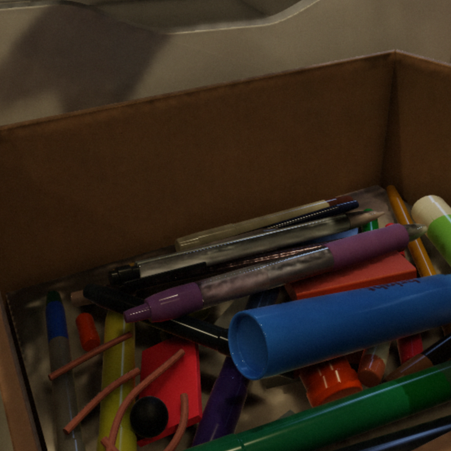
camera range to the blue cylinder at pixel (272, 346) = 16.1 cm.
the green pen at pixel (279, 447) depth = 16.5 cm.
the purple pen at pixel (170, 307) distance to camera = 20.8 cm.
